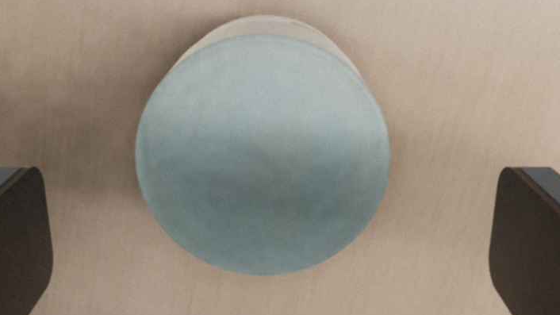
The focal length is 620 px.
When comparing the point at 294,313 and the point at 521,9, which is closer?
the point at 521,9

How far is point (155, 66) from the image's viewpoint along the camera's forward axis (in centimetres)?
16.8

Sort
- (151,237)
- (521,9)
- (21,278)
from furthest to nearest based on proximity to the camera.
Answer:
(151,237)
(521,9)
(21,278)

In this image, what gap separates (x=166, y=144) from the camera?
12.8 cm

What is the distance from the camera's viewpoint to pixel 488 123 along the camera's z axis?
0.174 metres

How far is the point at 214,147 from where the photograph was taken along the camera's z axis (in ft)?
0.421

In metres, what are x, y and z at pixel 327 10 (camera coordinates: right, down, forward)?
(0.013, -0.039, 0.164)

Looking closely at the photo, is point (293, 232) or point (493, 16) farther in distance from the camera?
point (493, 16)

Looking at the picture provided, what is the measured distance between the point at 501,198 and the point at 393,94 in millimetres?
71

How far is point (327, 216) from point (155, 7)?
7.4 cm

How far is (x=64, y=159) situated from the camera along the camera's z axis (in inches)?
6.97

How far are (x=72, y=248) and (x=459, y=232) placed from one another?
11.5cm

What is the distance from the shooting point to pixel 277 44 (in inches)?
4.78

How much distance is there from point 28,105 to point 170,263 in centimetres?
6.1

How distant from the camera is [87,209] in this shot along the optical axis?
182 mm

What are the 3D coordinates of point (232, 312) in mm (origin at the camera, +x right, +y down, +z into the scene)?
(-15, 48, 194)

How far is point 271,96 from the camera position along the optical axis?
0.125 meters

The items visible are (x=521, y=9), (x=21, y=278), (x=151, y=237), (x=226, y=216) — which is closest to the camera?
(x=21, y=278)

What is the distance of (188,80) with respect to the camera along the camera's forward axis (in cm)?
12.4

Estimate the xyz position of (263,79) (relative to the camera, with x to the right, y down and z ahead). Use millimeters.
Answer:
(-3, -15, 124)

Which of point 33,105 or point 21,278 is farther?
point 33,105

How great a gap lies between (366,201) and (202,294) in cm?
8.0

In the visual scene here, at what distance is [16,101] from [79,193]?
1.23 inches
